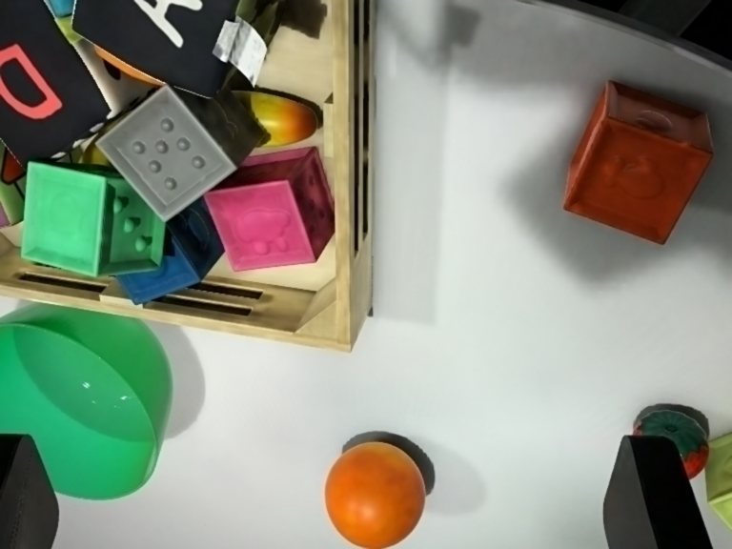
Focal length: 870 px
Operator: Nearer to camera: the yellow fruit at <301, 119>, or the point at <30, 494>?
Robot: The point at <30, 494> is closer to the camera.
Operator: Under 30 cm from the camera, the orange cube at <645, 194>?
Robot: no
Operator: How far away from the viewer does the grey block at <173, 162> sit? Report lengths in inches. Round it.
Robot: It's roughly 18 in from the lens.
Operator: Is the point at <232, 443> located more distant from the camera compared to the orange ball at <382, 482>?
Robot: yes
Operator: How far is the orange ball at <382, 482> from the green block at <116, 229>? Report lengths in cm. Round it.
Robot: That's roughly 25 cm.
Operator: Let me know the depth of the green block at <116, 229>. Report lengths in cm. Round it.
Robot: 47 cm or so.
